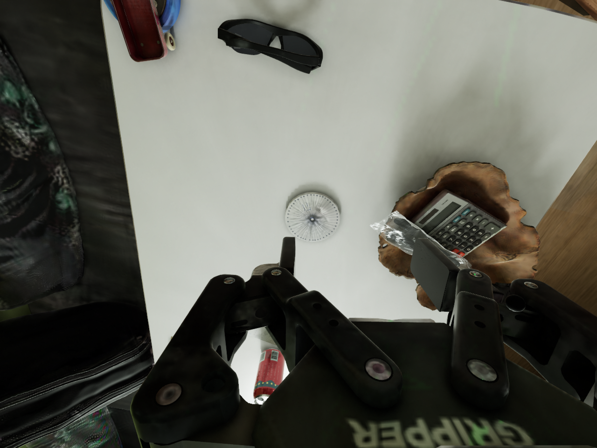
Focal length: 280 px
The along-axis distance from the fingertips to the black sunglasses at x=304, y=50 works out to 30.3 cm.
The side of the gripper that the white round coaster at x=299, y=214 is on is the left.
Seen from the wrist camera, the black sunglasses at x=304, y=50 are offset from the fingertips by 2.5 cm left.
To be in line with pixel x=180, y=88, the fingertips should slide 21.7 cm left.
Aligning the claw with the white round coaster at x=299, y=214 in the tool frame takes 3.2 cm left and 10.5 cm down.
